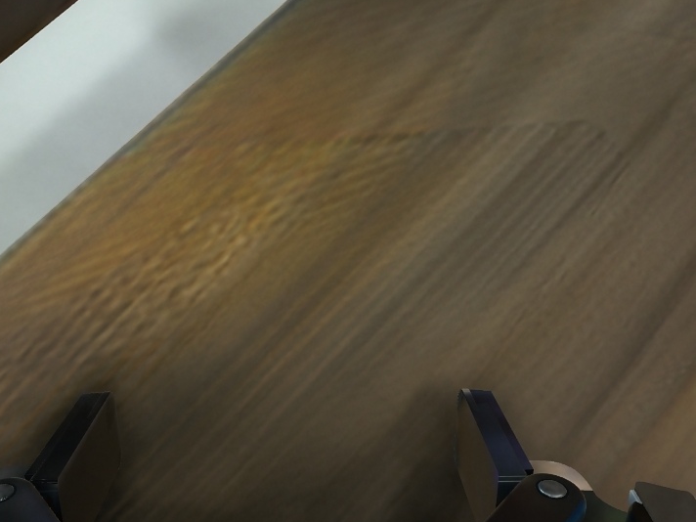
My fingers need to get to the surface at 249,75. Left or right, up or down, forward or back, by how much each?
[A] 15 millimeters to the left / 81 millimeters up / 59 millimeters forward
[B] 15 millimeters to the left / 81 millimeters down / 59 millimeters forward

[A] 15 millimeters to the left / 81 millimeters up / 59 millimeters forward

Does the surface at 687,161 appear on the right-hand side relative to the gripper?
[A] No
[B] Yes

[B] Yes

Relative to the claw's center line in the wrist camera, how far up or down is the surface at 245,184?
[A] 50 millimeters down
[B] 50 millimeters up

[B] 50 millimeters up

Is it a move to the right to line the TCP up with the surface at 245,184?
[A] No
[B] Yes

[A] No

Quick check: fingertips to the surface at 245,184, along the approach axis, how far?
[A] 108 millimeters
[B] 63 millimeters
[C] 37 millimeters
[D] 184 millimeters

[C] 37 millimeters

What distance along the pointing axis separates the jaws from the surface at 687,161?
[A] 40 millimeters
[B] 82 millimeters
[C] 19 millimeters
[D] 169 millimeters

[A] 40 millimeters

